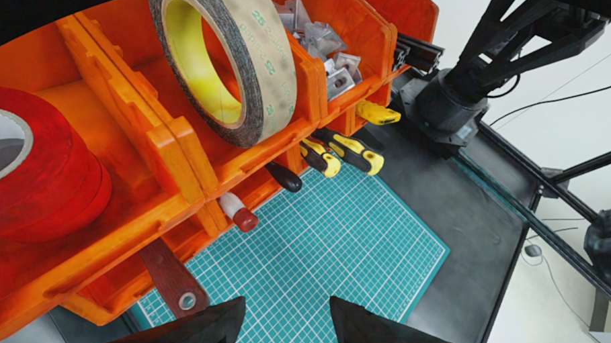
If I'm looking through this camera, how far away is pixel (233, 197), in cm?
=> 23.4 centimetres
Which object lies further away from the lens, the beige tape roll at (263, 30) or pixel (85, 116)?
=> pixel (85, 116)
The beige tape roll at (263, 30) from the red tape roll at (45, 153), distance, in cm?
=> 10.6 centimetres
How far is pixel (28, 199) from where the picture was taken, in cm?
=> 8.8 centimetres
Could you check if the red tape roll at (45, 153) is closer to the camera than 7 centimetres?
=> no
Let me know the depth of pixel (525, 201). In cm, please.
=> 61.3 centimetres
